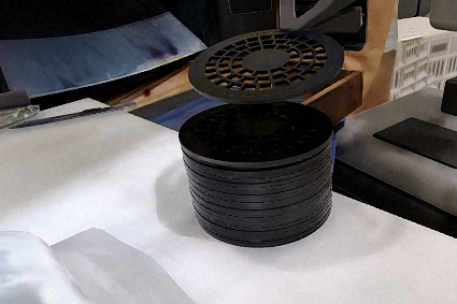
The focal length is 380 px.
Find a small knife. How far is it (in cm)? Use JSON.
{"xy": [70, 116], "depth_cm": 43.2}
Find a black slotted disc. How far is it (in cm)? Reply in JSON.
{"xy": [197, 72], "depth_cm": 23.9}
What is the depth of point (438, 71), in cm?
151.0
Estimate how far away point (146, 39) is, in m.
0.91
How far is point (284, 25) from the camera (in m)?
0.28
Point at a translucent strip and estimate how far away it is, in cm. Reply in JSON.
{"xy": [12, 118], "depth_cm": 41.9}
